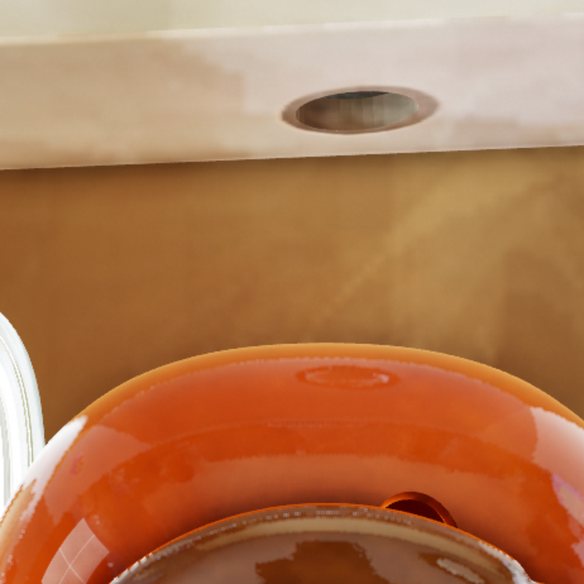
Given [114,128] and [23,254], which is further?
[23,254]

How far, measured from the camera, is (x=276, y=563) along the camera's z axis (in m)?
0.063

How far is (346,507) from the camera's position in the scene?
6.5cm

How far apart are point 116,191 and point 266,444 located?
0.081m

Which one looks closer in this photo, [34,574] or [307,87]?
[34,574]

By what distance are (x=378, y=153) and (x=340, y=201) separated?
1.2 cm

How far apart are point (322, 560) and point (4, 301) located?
0.331 ft

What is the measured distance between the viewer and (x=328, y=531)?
6.3 centimetres

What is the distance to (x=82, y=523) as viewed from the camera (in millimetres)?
75

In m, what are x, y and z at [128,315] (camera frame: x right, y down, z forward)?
(-0.032, 0.005, 0.141)

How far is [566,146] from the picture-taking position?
0.457ft

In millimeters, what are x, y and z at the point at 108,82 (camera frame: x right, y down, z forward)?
(-25, -28, 97)

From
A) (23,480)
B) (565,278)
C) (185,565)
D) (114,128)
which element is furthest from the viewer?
(565,278)

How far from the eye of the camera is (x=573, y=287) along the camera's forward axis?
5.48 inches

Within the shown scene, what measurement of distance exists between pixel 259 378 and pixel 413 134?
2.45 inches

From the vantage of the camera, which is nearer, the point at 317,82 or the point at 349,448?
the point at 349,448

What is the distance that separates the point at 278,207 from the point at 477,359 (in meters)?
0.048

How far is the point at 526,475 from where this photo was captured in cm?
7.5

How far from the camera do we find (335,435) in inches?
3.01

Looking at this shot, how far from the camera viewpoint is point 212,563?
0.209 feet

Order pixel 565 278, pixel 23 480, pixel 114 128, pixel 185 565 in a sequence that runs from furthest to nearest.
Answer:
pixel 565 278 > pixel 114 128 > pixel 23 480 > pixel 185 565

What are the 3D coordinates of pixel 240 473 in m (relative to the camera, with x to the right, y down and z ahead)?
(-0.005, 0.018, 0.074)
